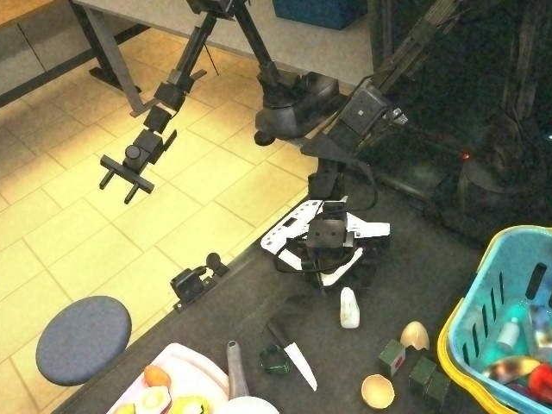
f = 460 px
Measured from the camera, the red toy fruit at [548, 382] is 57.0 cm away.
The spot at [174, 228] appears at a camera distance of 207.5 cm.
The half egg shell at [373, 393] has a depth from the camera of 64.0 cm.
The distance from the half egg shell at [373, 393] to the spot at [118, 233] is 172.7 cm.
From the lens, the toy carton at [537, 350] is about 60.3 cm away.
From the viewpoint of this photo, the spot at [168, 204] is 220.3 cm away.
